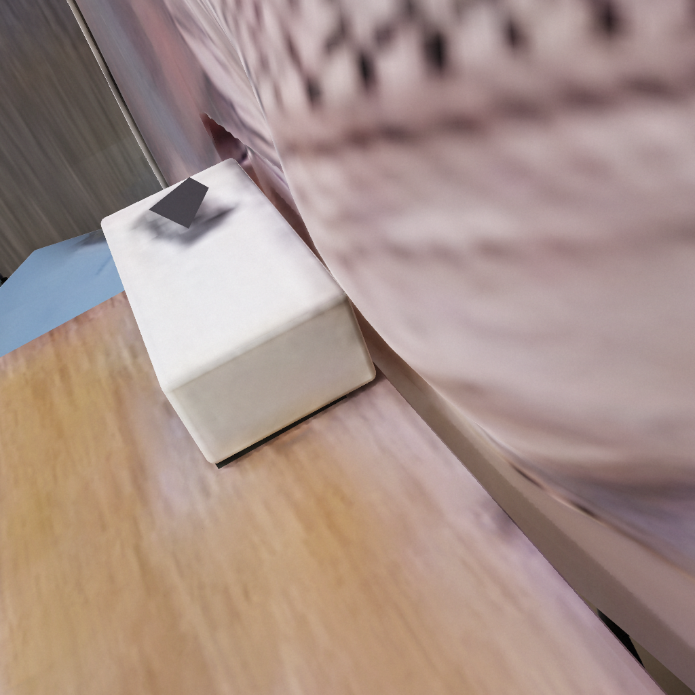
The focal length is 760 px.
camera range to the white box at (267, 323):
26 cm
farther object (the point at (136, 205) | the point at (547, 577)):
the point at (136, 205)
estimated depth of the point at (233, 461):
28 cm
the point at (474, 643) camera depth:
21 cm
lens-to-point at (126, 482) distance:
29 cm
farther-by the point at (180, 382) vs the point at (519, 604):
4 cm
d(the white box at (267, 323), the point at (126, 482)):
9 cm
